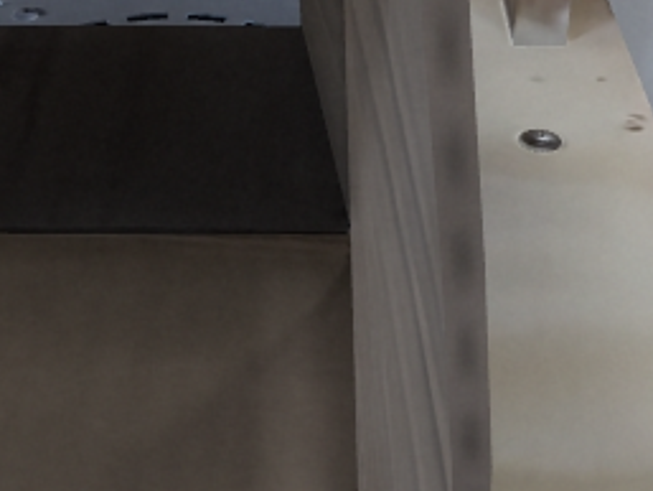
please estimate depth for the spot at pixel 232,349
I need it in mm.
364 mm.
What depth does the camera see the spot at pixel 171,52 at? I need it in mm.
471 mm.
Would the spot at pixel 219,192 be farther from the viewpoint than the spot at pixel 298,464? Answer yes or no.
Yes.
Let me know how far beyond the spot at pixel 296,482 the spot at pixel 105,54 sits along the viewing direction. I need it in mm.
145 mm.
